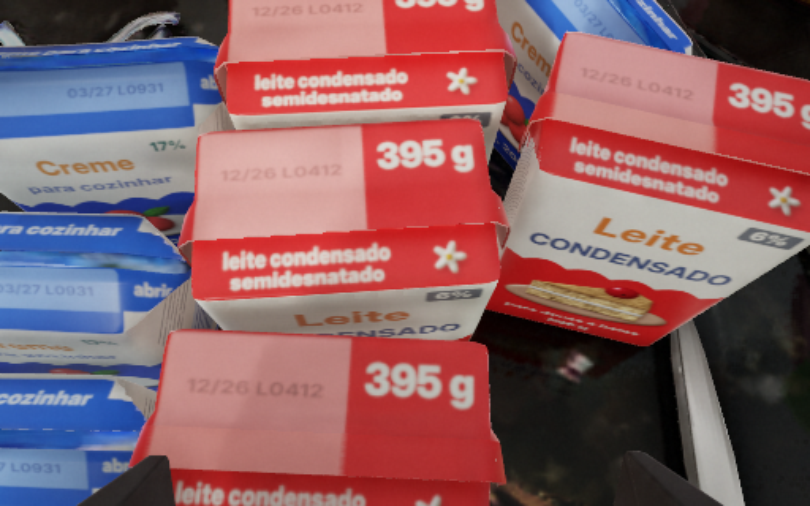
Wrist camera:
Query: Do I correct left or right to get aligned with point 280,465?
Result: left
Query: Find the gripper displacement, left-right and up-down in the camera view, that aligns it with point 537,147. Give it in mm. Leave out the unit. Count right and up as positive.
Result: (33, 36)
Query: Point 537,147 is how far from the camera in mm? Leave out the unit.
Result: 160
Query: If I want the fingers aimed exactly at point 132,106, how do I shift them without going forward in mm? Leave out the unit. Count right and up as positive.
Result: (-71, 38)
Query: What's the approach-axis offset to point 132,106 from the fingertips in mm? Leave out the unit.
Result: 102
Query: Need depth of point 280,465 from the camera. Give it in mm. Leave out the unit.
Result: 128
